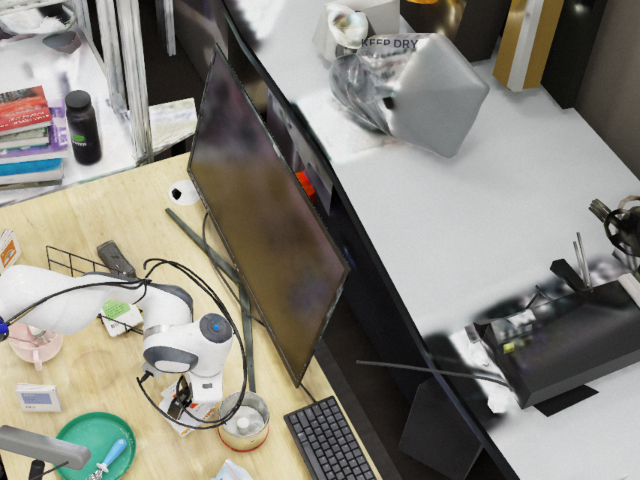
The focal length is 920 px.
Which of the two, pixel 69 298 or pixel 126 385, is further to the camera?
pixel 126 385

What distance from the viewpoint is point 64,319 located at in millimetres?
1680

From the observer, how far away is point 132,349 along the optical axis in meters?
2.228

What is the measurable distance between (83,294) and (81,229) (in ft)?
2.516

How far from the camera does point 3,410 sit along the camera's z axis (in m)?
2.103

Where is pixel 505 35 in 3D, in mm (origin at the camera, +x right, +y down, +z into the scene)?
(555, -612, 2760)

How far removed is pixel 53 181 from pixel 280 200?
0.870 metres

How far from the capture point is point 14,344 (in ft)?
6.919

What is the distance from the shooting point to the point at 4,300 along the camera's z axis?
5.357ft

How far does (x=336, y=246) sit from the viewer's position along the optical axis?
1.845 metres

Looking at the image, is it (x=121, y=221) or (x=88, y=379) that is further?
(x=121, y=221)

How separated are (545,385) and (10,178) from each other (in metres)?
1.531

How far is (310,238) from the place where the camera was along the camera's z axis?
1.936m

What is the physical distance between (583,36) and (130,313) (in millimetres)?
1511

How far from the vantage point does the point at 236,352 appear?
2.246m

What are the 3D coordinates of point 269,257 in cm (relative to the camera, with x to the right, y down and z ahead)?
(-11.7, 4.1, 212.9)

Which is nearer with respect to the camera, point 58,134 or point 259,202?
point 259,202
